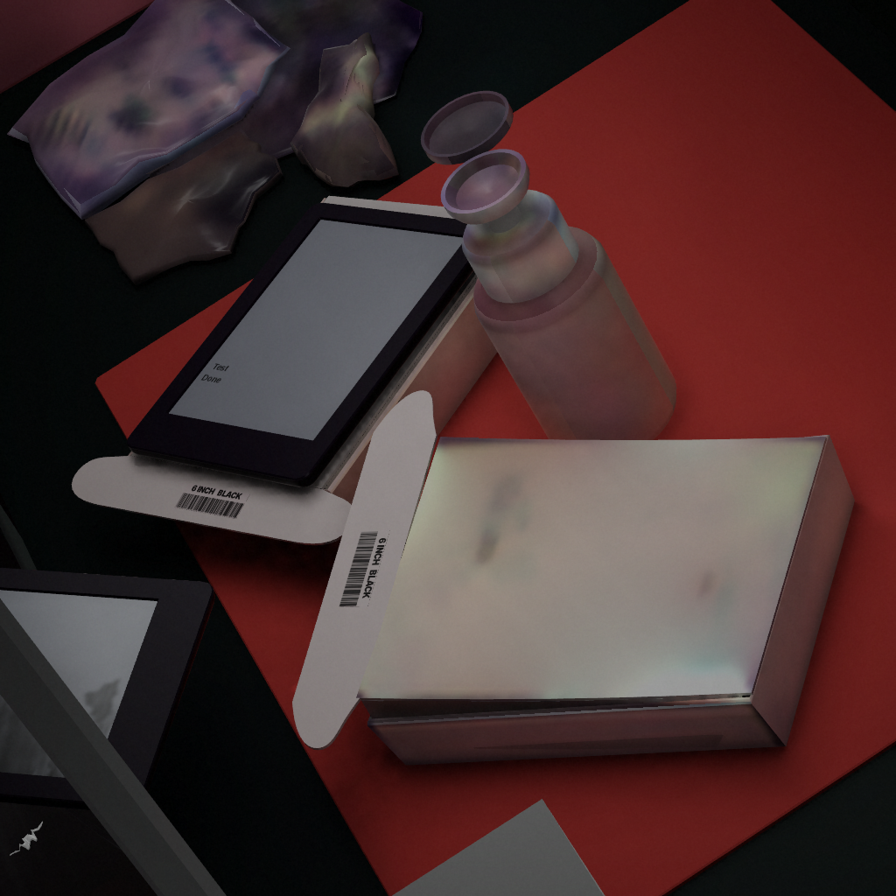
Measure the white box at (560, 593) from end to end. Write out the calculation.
Physical span ~ 20.3 cm
Endpoints: (332, 568), (820, 622)
Span in pixels = sqrt((820 - 332)**2 + (622 - 568)**2) = 491 px
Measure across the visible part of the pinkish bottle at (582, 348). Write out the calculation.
Physical span ~ 5.8 cm
Endpoints: (518, 386), (640, 316)
Span in pixels = sqrt((640 - 518)**2 + (386 - 316)**2) = 141 px
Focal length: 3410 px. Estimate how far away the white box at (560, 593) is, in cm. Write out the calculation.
Distance = focal length * physical span / span in pixels = 3410 * 20.3 / 491 = 141.0 cm
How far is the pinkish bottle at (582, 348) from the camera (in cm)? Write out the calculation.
Distance = focal length * physical span / span in pixels = 3410 * 5.8 / 141 = 140.3 cm
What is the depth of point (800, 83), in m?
1.57
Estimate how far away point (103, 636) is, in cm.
138.4
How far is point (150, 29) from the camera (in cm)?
182.9
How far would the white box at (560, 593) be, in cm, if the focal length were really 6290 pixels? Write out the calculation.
Distance = focal length * physical span / span in pixels = 6290 * 20.3 / 491 = 260.1 cm
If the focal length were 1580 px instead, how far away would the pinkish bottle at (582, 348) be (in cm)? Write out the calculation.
Distance = focal length * physical span / span in pixels = 1580 * 5.8 / 141 = 65.0 cm
